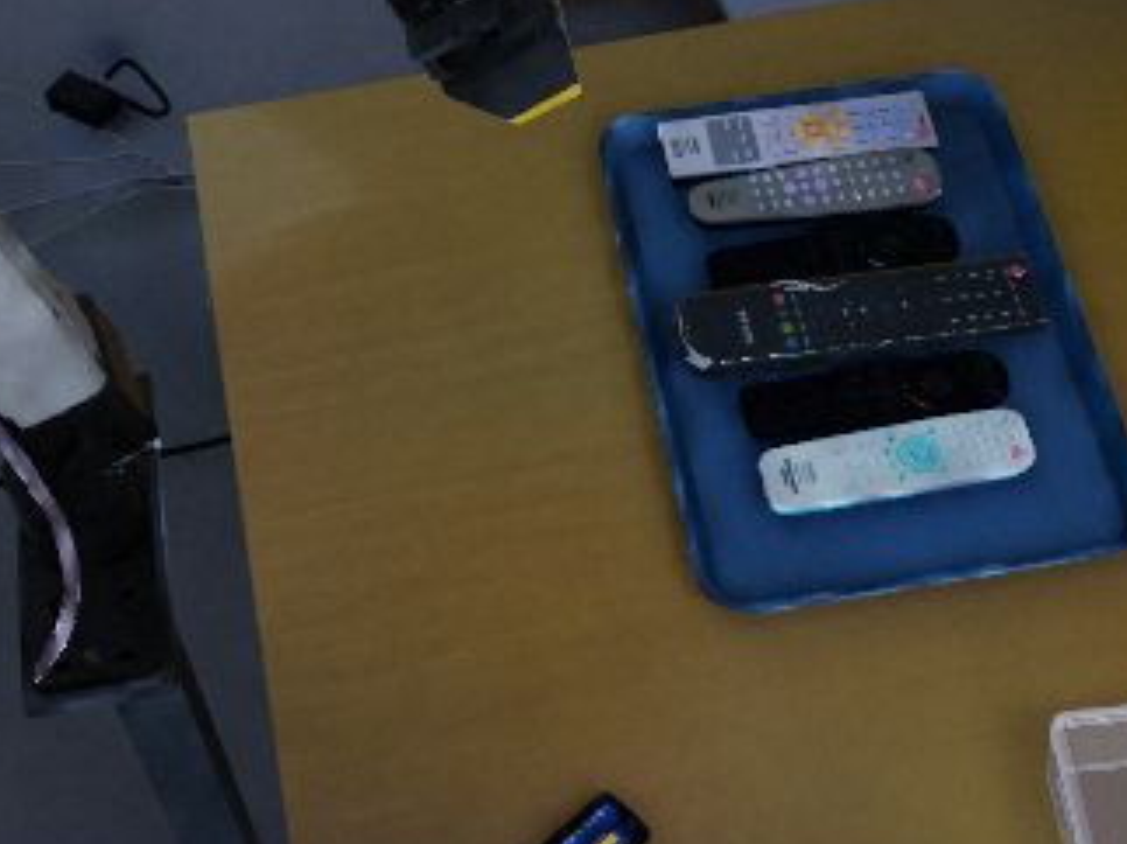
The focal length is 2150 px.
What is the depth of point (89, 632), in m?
1.149
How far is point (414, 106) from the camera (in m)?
1.390
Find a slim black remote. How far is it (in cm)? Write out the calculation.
Pixel: (775, 418)
Edge pixels: (742, 418), (1007, 374)
Size in pixels = √((1007 - 742)² + (418 - 374)²) = 269 px
Real size ≈ 15.7 cm
Depth = focal length × real size / size in pixels = 2150 × 15.7 / 269 = 125.5 cm
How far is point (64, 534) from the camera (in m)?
1.054
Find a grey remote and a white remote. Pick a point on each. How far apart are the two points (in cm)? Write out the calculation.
Grey remote: at (764, 201), depth ≈ 131.1 cm
White remote: at (915, 446), depth ≈ 120.4 cm
Difference across the image ≈ 16.9 cm
Depth difference = 131.1 - 120.4 = 10.7 cm
Total distance = √(difference across the image² + depth difference²) = √(16.9² + 10.7²) = 20.0 cm
